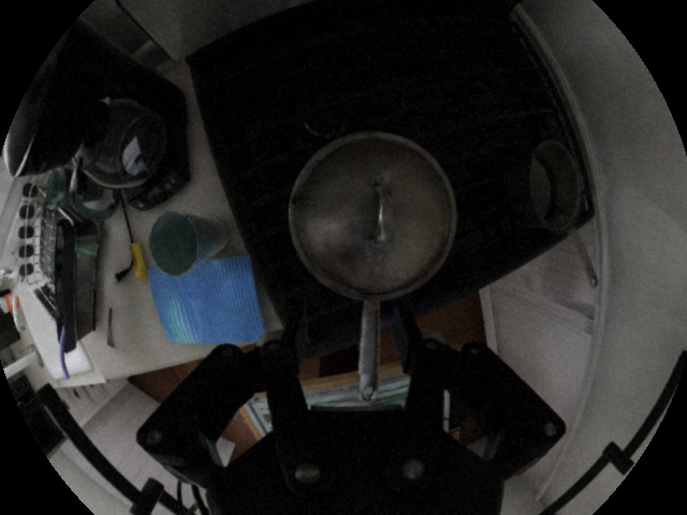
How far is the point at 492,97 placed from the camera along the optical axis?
39.2cm

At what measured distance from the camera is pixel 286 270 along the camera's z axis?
1.364 feet

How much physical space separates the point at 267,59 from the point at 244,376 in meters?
0.460

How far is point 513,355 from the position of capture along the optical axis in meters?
1.139

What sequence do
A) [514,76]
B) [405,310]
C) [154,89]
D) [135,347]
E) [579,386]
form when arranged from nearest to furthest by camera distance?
[405,310]
[154,89]
[514,76]
[135,347]
[579,386]

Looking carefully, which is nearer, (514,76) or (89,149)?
(89,149)

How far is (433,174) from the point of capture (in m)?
0.264

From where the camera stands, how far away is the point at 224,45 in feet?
0.877

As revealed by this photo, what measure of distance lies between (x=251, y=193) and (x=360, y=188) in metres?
0.220

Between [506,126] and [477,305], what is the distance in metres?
1.282

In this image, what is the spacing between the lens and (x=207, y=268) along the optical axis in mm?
369

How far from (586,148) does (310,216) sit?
2.351ft

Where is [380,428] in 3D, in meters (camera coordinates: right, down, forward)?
(0.011, 0.051, 0.061)

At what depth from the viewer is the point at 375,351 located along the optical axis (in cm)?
29.3

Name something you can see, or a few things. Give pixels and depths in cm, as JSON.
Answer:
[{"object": "small silver pot", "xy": [537, 172], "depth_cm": 35.4}, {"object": "blue fabric", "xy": [203, 293], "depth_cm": 37.3}, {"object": "large silver pot", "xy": [364, 376], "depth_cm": 29.3}, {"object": "black stovetop", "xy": [220, 151], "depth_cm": 34.1}, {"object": "teal cup", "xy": [177, 235], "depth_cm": 32.7}, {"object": "glass coffee carafe", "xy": [101, 161], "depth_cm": 20.8}]

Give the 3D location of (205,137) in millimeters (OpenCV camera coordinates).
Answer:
(-253, -219, 366)

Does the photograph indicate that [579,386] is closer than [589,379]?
No

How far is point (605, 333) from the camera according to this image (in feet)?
1.469
